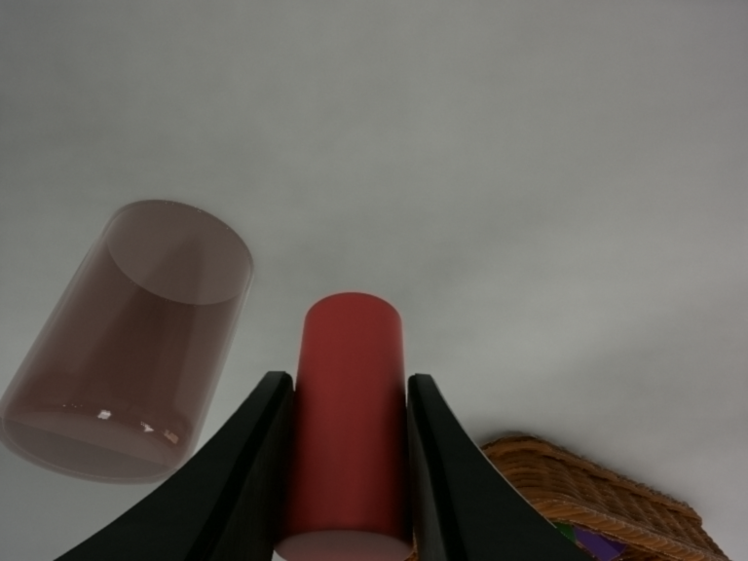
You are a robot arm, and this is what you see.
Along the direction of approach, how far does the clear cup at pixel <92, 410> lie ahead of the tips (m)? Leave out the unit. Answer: 0.011
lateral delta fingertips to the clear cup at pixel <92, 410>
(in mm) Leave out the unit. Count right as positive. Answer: -74
